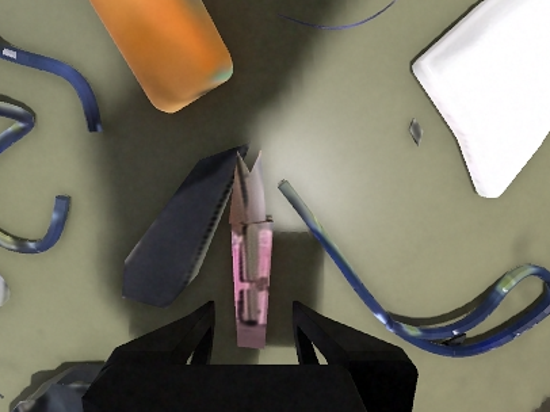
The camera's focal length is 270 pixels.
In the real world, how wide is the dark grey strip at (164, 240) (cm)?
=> 3.1 cm
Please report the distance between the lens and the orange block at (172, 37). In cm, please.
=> 10.8 cm
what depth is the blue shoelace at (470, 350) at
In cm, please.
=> 15.9 cm
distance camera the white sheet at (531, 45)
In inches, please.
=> 4.7 in
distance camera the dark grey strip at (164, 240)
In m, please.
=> 0.148 m
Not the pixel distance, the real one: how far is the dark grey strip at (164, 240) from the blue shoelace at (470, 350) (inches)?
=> 7.5 in
